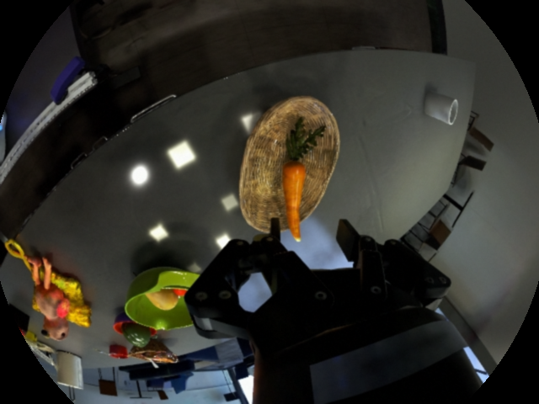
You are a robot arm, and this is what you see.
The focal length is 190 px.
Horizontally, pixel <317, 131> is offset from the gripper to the right.
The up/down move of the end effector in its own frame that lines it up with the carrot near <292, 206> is 1.3 inches down.
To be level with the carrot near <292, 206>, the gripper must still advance 5.7 inches.
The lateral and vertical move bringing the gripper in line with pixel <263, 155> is 1.9 inches to the left and 2.0 inches up.
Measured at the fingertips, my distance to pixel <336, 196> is 12.2 inches.
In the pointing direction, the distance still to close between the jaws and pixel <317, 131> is 5.3 inches.
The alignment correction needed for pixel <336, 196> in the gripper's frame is 4.8 inches to the right and 2.2 inches down.
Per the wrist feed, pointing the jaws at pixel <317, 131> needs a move up.
